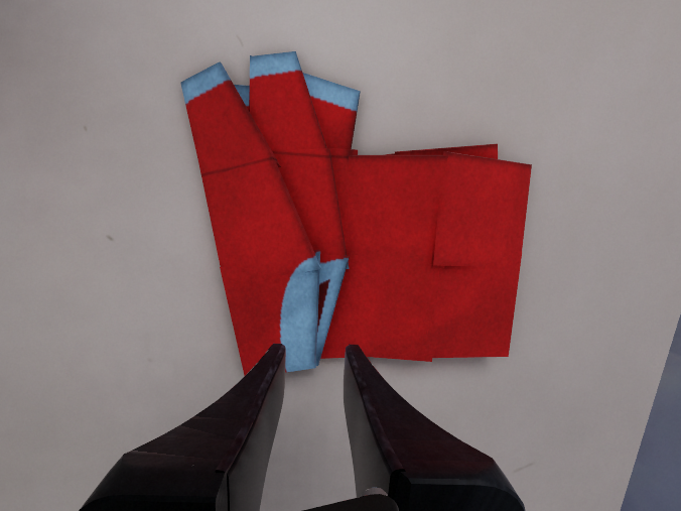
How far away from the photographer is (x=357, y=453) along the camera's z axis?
0.08 metres

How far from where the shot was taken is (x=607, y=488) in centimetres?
30.3

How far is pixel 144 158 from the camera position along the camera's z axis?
17.1 centimetres

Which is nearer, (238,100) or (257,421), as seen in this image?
(257,421)

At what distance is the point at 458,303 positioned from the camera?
0.675ft

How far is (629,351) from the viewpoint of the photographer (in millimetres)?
282

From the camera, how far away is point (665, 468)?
370mm

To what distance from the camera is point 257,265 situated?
0.18 m

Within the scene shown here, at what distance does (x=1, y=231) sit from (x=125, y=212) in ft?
0.27

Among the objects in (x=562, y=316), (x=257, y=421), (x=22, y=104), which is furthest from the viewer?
(x=562, y=316)

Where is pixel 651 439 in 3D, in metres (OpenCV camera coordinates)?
(0.425, 0.252, 0.388)

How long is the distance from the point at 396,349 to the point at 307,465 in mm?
137

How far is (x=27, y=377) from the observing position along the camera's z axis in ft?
0.58

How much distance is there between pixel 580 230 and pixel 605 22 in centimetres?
18.0

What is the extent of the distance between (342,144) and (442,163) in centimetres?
7.5

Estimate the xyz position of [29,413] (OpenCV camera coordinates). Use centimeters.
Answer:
(-23.8, 11.9, 18.0)

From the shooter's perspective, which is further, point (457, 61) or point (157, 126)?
point (457, 61)
